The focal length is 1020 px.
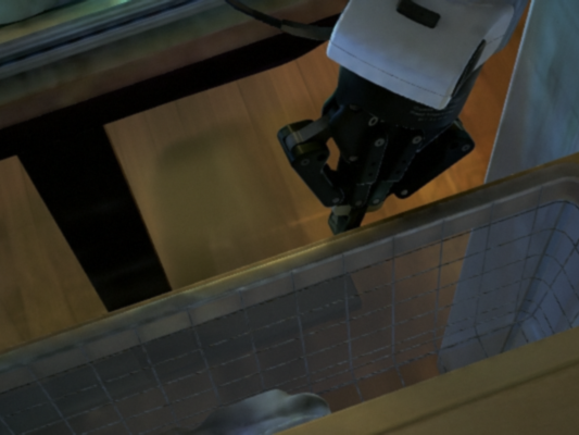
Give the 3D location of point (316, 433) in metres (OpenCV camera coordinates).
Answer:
(0.012, 0.098, 0.462)

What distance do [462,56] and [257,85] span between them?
1331 millimetres

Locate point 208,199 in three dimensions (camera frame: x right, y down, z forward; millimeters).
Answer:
(-136, -30, 1692)

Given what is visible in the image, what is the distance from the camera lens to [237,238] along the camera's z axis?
1.657 metres

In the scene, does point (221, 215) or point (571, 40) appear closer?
point (571, 40)

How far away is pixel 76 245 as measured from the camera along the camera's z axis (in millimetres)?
1057

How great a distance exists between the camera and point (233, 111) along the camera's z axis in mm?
1769

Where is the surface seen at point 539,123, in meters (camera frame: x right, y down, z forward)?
(0.206, -0.077, 0.837)

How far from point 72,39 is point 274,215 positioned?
908 millimetres

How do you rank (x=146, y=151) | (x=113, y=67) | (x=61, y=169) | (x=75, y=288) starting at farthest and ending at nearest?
(x=146, y=151) > (x=75, y=288) > (x=61, y=169) > (x=113, y=67)

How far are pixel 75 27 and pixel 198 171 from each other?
95.0 cm

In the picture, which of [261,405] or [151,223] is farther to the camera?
[151,223]

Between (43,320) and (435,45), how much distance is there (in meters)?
1.245

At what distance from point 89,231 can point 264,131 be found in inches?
29.20

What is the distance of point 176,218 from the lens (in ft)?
5.510

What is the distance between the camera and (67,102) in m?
0.809

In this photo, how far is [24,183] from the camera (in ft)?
5.657

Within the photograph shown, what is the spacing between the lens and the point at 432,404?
0.465m

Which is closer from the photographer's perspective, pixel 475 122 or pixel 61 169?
pixel 61 169

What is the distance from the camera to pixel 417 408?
46.5 cm

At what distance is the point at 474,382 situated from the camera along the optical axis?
0.469 m

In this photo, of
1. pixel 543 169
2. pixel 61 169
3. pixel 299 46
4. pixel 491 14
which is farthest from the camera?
pixel 61 169

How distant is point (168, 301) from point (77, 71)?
0.816 feet
